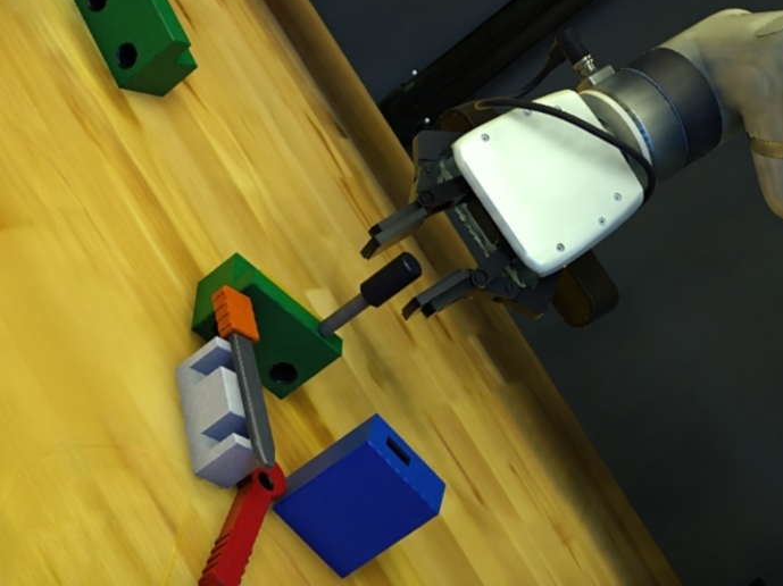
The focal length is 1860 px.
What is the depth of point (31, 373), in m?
0.98
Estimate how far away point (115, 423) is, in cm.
101.5
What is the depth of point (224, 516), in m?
1.04
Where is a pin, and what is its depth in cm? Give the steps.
Location: (382, 289)
Edges: (319, 333), (417, 260)
Apparent size = sqrt((417 - 319)**2 + (333 - 260)**2) = 122 px
Real size ~ 7.8 cm
Depth = focal length * real size / apparent size = 1860 * 7.8 / 122 = 118.9 cm
